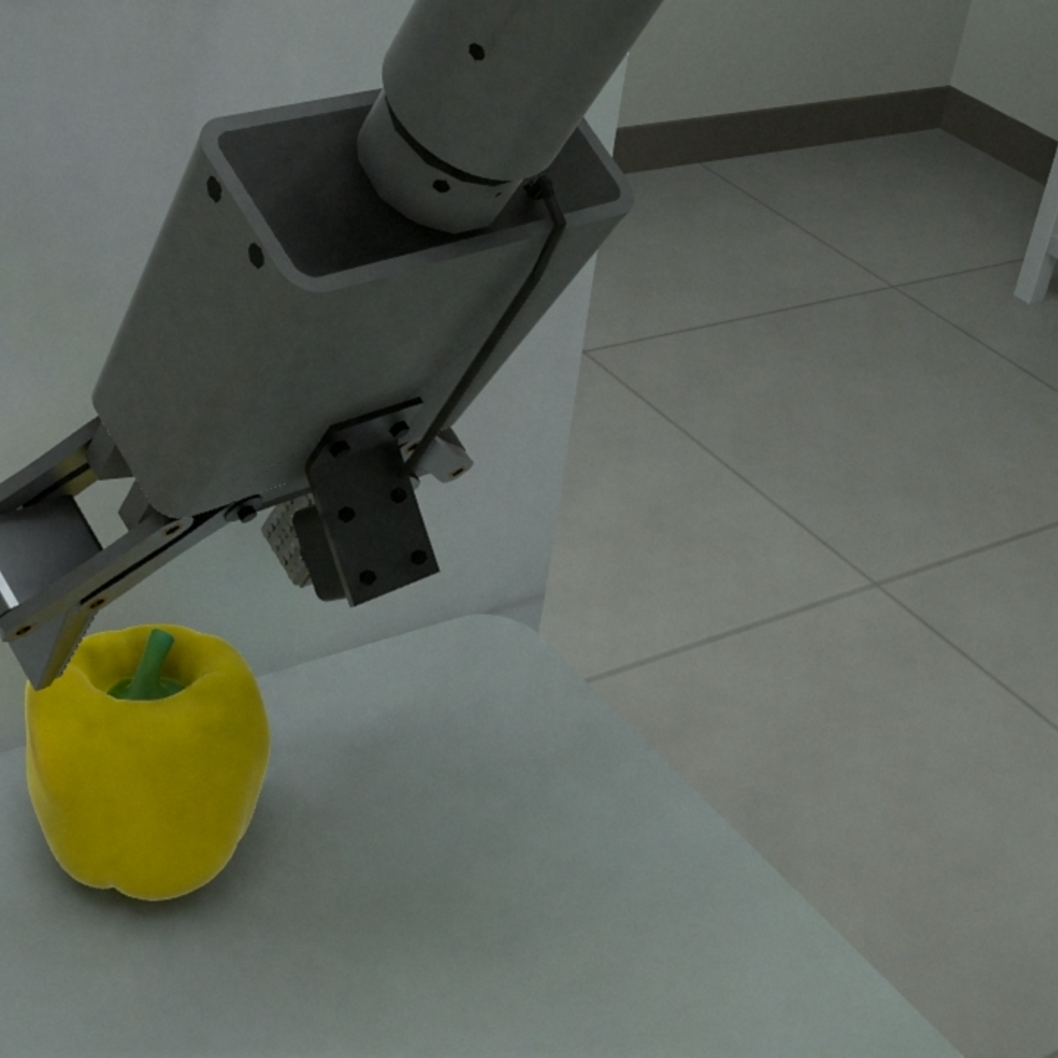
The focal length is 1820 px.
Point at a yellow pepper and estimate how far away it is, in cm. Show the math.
Location: (175, 789)
Edge pixels: (145, 624), (152, 900)
Apparent size = √((152 − 145)² + (900 − 624)²) = 276 px
Physical size ≈ 8.6 cm
Depth = focal length × physical size ÷ apparent size = 1820 × 8.6 ÷ 276 = 56.7 cm
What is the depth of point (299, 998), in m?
0.55
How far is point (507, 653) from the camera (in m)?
0.71
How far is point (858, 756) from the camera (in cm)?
187.1
